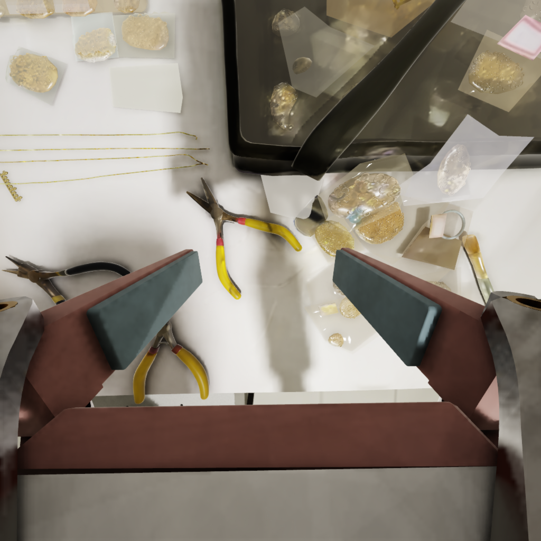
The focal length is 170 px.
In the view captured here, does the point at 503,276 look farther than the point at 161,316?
Yes

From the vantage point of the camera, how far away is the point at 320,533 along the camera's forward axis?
0.038ft

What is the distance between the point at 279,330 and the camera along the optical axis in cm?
19.0

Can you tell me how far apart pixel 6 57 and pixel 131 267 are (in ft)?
0.733

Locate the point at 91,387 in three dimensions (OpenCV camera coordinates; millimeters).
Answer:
(-43, 28, 41)

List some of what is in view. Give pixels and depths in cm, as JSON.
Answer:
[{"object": "yellow handled pliers", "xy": [221, 216], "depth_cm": 16.9}, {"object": "clear bag", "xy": [479, 158], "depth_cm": 14.0}, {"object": "black handled pliers", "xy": [33, 274], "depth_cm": 17.3}]

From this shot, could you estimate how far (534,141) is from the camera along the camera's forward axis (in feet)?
0.468

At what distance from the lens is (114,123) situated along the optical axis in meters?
0.167

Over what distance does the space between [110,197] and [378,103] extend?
0.839 feet

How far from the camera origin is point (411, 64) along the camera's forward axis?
4.99 inches

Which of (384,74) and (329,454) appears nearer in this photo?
(329,454)

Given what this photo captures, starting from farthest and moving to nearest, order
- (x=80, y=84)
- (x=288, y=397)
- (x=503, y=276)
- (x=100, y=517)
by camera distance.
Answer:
(x=288, y=397), (x=503, y=276), (x=80, y=84), (x=100, y=517)

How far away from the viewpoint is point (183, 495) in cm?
1.3

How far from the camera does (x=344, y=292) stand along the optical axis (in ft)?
0.279

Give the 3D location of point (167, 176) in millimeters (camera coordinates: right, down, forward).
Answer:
(-106, -96, 172)

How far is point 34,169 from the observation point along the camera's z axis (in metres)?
0.170

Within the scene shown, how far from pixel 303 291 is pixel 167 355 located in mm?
170

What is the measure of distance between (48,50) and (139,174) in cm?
13.4
